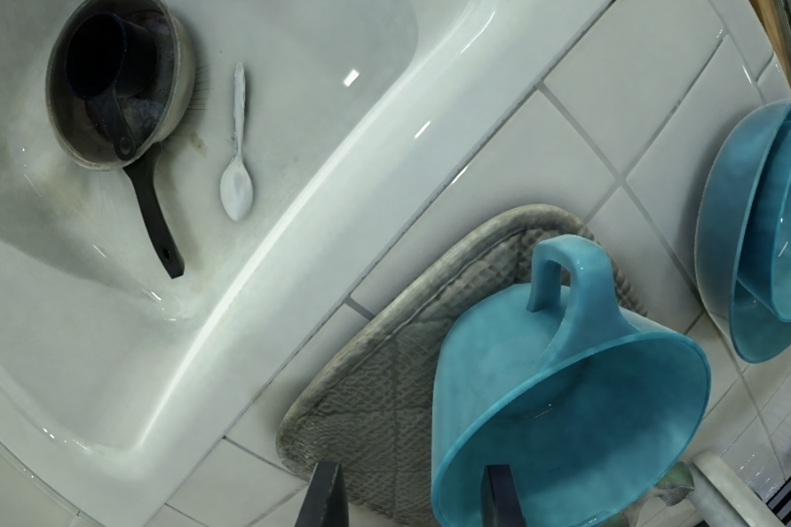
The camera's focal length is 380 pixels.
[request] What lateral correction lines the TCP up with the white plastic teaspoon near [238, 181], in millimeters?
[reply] left 160
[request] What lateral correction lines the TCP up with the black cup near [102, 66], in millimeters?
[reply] left 313
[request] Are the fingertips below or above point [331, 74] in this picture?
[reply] below
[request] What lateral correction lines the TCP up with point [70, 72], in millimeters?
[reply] left 308
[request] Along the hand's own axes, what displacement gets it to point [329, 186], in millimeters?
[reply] left 33, then up 85, then forward 57
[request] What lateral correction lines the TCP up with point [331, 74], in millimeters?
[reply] left 78
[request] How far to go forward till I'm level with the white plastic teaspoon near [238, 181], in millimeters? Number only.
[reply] 224
